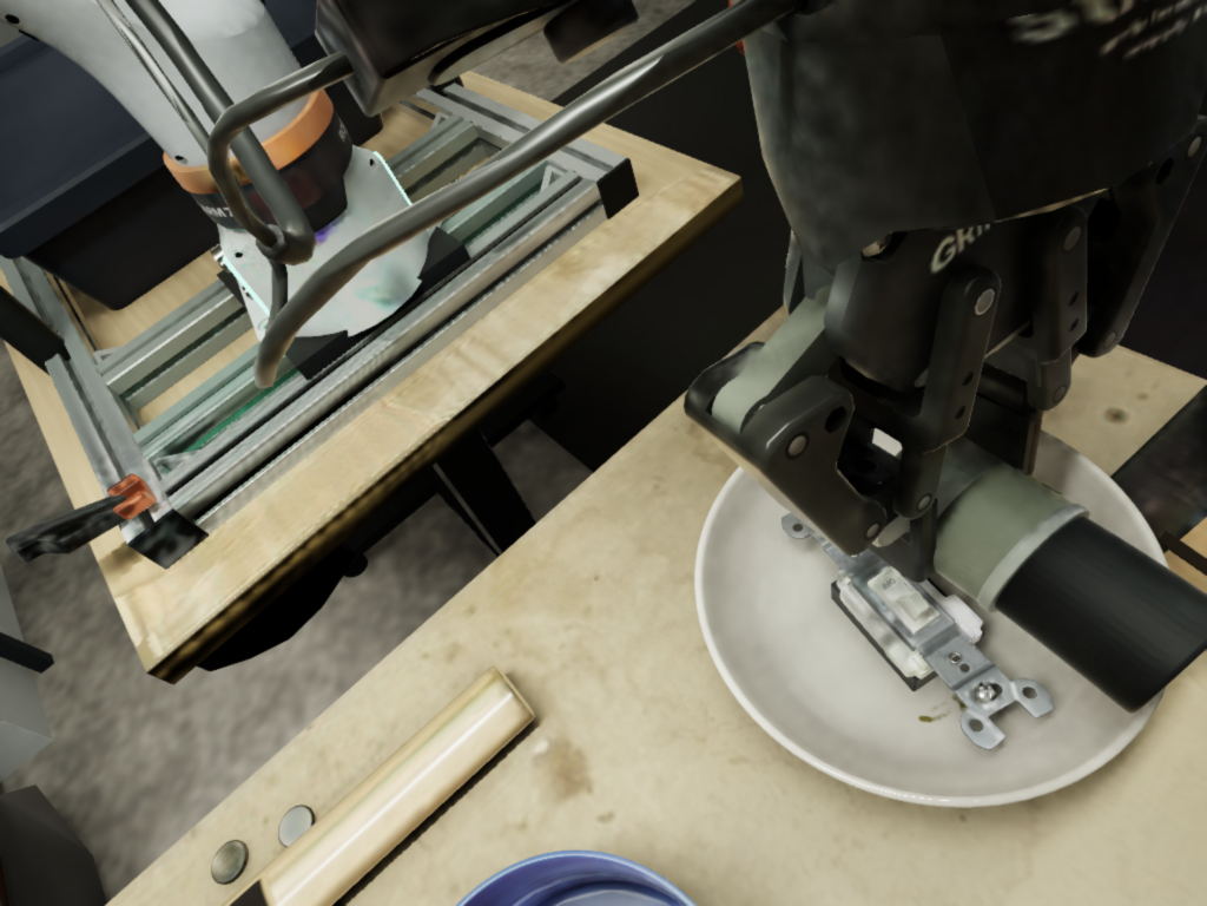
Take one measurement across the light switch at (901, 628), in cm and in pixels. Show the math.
Physical size ≈ 3.2 cm
Endpoints: (877, 651), (942, 591)
Size in the image = √((942 - 877)² + (651 - 591)²) = 88 px
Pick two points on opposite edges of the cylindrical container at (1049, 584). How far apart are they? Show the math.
Physical size ≈ 3.3 cm
Endpoints: (1019, 627), (1093, 522)
Size in the image = √((1093 - 1019)² + (627 - 522)²) = 128 px
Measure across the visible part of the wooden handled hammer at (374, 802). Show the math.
Physical size ≈ 2.7 cm
Endpoints: (358, 784), (405, 837)
Size in the image = √((405 - 358)² + (837 - 784)²) = 71 px
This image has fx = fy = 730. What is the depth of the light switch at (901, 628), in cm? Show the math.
Depth = focal length × physical size / size in the image = 730 × 3.2 / 88 = 26.5 cm
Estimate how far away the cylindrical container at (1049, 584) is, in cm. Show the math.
Depth = focal length × physical size / size in the image = 730 × 3.3 / 128 = 18.8 cm
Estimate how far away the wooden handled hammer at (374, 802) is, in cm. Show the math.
Depth = focal length × physical size / size in the image = 730 × 2.7 / 71 = 27.8 cm
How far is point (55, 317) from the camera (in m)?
0.75
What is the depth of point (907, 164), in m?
0.12
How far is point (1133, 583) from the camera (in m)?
0.18
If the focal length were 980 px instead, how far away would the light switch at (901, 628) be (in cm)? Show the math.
Depth = focal length × physical size / size in the image = 980 × 3.2 / 88 = 35.6 cm
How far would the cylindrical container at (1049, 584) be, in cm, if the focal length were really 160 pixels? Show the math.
Depth = focal length × physical size / size in the image = 160 × 3.3 / 128 = 4.1 cm
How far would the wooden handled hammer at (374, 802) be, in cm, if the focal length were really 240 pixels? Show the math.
Depth = focal length × physical size / size in the image = 240 × 2.7 / 71 = 9.1 cm
